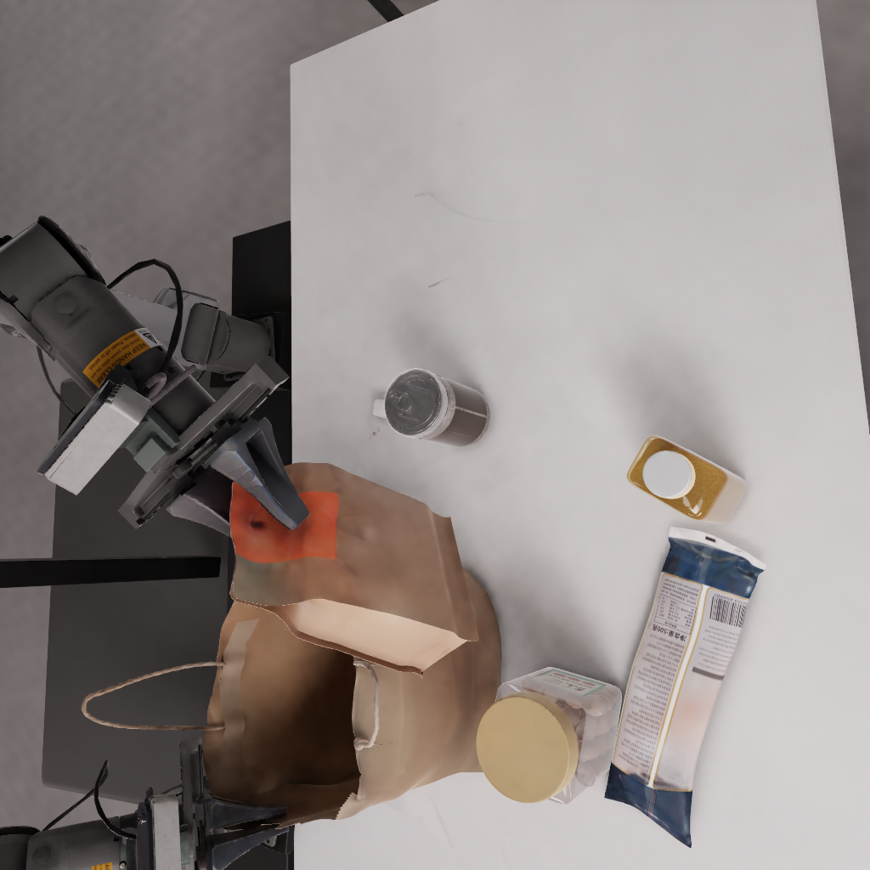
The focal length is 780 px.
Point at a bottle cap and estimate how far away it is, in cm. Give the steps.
Position in the image: (662, 477)
Edge pixels: (643, 468), (694, 481)
Span in pixels = √((694 − 643)² + (481 − 468)²) = 53 px
True span ≈ 4.5 cm
Depth = focal length × true span ÷ span in pixels = 780 × 4.5 ÷ 53 = 66.2 cm
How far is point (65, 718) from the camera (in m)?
1.340
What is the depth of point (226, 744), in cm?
76.5
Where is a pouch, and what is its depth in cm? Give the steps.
Position in the image: (402, 556)
Edge pixels: (230, 524), (470, 601)
Span in pixels = √((470 − 230)² + (601 − 524)²) = 252 px
True span ≈ 18.2 cm
Depth = focal length × true span ÷ span in pixels = 780 × 18.2 ÷ 252 = 56.3 cm
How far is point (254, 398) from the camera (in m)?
0.498
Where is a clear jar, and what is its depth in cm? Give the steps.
Position in the image: (522, 761)
Edge pixels: (482, 769), (571, 725)
Span in pixels = √((571 − 482)² + (769 − 725)²) = 99 px
True span ≈ 9.5 cm
Depth = focal length × true span ÷ span in pixels = 780 × 9.5 ÷ 99 = 74.8 cm
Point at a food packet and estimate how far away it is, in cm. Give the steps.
Position in the image: (697, 587)
Edge pixels: (645, 816), (719, 538)
Span in pixels = √((719 − 645)² + (816 − 538)²) = 288 px
True span ≈ 28.7 cm
Depth = focal length × true span ÷ span in pixels = 780 × 28.7 ÷ 288 = 77.7 cm
